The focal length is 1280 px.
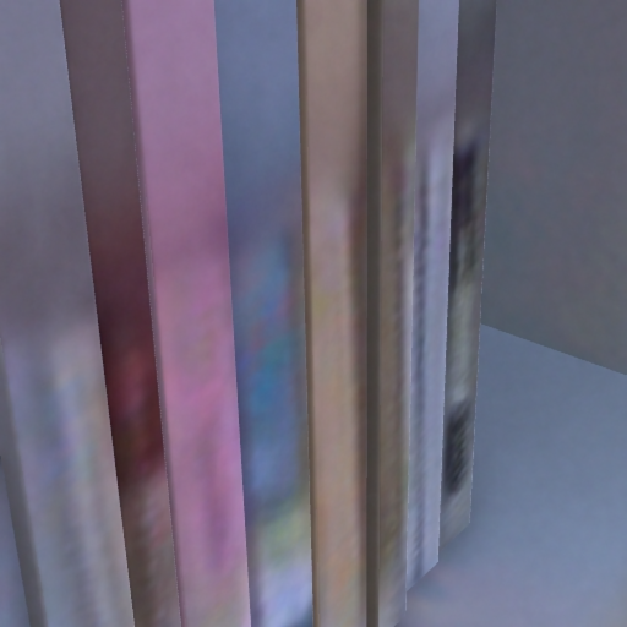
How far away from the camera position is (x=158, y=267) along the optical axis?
0.242 m

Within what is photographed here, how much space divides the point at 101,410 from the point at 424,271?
11.7 cm

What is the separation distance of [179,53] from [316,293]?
0.255 feet

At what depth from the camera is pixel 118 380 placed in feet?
0.798

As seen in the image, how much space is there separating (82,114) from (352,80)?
0.257ft

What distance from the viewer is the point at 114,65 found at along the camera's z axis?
218mm

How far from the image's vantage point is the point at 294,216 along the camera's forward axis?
27.6 centimetres

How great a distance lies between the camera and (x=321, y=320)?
295 millimetres

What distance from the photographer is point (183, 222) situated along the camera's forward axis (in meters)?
0.244

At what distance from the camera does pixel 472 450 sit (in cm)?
38.9

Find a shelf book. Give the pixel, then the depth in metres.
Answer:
(170, 48), 0.227 metres

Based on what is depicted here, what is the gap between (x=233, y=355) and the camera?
0.884 feet

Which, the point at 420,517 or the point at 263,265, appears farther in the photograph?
the point at 420,517

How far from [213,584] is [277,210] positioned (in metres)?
0.087

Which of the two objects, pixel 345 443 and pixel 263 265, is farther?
pixel 345 443

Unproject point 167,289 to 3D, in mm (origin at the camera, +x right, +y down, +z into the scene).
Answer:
(-28, -5, 246)

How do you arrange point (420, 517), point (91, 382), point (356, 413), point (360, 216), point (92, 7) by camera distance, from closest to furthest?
point (92, 7) → point (91, 382) → point (360, 216) → point (356, 413) → point (420, 517)

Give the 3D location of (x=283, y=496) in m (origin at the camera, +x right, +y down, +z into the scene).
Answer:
(-0.007, 0.044, 0.306)
